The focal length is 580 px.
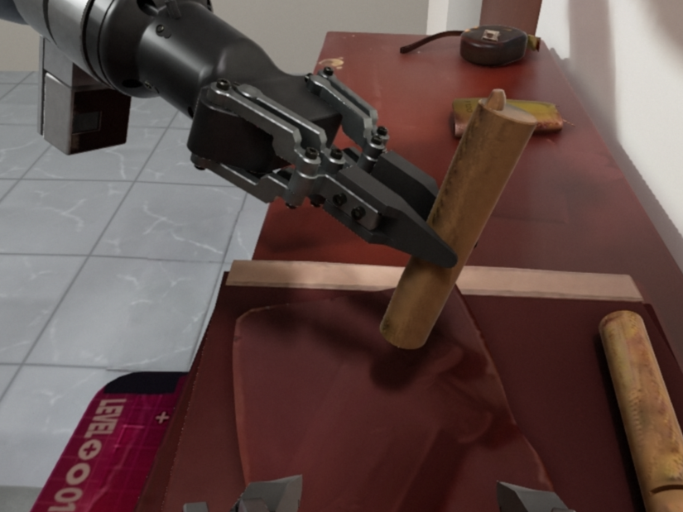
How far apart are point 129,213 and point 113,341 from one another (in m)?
0.494

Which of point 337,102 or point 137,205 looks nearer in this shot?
point 337,102

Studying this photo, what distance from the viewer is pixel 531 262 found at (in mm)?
396

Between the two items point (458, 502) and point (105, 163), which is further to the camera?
point (105, 163)

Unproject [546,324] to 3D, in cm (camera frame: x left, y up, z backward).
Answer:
(-12.1, -4.1, -34.0)

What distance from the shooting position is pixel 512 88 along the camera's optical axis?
631mm

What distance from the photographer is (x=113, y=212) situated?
1.670 m

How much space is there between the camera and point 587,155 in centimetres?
51.1

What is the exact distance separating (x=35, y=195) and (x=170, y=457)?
1.693 m

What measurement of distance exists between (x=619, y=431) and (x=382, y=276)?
16.2 cm

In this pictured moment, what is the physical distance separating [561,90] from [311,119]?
0.458 metres

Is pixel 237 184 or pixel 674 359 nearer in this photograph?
pixel 237 184

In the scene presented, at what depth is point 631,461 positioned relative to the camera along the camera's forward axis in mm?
270

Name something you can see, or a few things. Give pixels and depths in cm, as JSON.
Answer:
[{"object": "light wooden dowel", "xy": [627, 353], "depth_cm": 29.2}]

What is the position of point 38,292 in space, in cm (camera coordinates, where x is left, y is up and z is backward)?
(71.5, -8.6, -141.3)

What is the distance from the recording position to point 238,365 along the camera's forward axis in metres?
0.317

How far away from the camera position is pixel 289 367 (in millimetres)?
317

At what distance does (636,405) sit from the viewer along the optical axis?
26.9 centimetres
